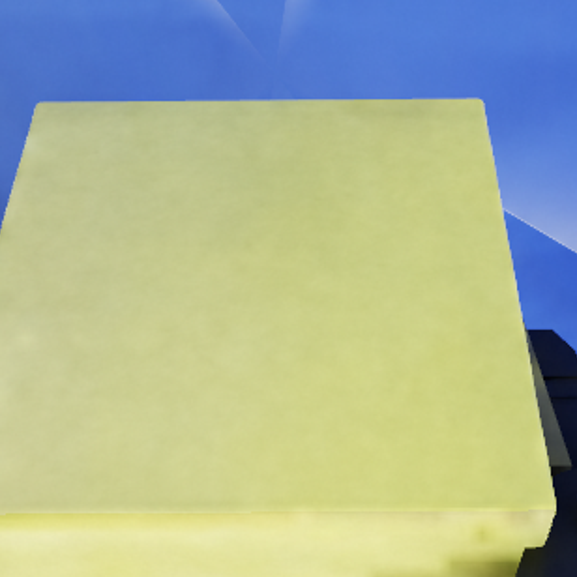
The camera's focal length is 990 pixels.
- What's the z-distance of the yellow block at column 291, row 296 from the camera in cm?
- The yellow block at column 291, row 296 lies at roughly 10.5 cm from the camera.
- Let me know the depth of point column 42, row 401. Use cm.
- The z-distance from the camera to point column 42, row 401 is 9.8 cm.
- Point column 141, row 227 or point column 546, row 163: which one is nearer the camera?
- Comparing how far point column 141, row 227 and point column 546, row 163 are from the camera, the nearer is point column 141, row 227.
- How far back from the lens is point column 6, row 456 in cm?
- Relative to the camera, point column 6, row 456 sits at a depth of 9.4 cm.
